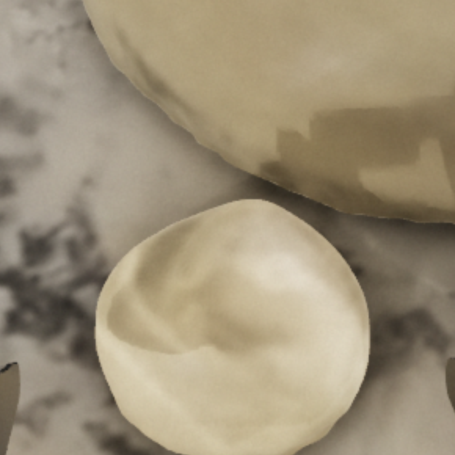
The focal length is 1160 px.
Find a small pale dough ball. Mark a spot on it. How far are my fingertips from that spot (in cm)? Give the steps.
Where the fingertips would meet: at (231, 368), depth ≈ 23.5 cm
Small pale dough ball: at (178, 320), depth ≈ 24.5 cm
Forward = object depth − fingertip depth = 24.5 − 23.5 = 1.0 cm
Right of the fingertips ≈ -1.1 cm
Down from the fingertips ≈ -0.9 cm
Distance = √(forward² + right² + down²) = √(1.0² + (-1.1)² + (-0.9)²) = 1.7 cm
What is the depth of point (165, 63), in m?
0.29
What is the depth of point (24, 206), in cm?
29.6
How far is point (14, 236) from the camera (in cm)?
29.2
